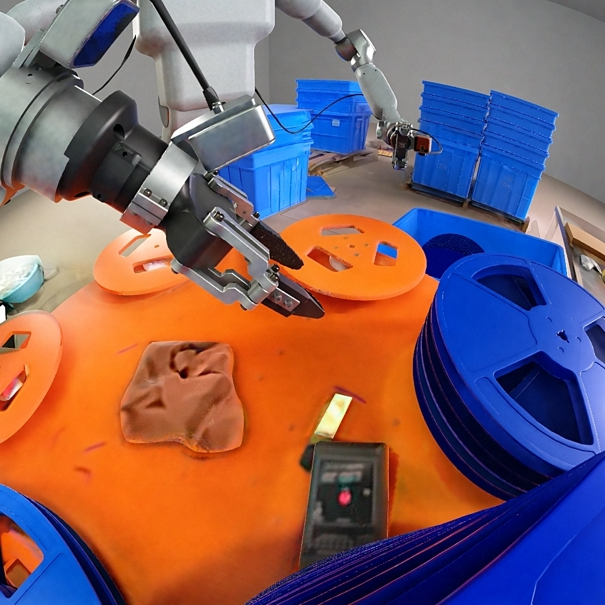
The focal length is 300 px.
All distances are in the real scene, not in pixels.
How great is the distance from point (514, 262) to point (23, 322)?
0.810 m

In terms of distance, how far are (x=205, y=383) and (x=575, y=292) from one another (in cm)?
52.1

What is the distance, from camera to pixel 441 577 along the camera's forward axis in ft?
0.105

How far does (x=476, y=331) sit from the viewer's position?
253 millimetres

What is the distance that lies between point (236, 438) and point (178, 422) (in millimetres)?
72

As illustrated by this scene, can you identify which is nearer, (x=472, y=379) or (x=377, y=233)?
(x=472, y=379)

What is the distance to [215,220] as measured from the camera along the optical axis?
139 millimetres

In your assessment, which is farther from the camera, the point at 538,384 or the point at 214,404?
the point at 214,404

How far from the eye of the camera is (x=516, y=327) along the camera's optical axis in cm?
25.6

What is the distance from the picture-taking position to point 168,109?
500 mm

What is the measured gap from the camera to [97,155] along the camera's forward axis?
108 mm

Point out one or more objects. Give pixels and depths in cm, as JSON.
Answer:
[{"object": "orange disc", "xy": [34, 356], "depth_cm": 31.9}, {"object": "blue spool", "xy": [496, 338], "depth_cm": 24.6}, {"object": "brown cloth", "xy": [195, 377], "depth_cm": 34.4}]

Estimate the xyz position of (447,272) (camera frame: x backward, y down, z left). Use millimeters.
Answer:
(-321, -35, -170)

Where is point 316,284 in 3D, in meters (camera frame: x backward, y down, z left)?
(-0.447, -0.027, -0.022)

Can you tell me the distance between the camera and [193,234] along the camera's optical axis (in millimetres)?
139

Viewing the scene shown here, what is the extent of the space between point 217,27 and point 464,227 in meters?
0.976

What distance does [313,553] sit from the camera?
19.3 cm

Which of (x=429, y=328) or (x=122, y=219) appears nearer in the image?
(x=122, y=219)
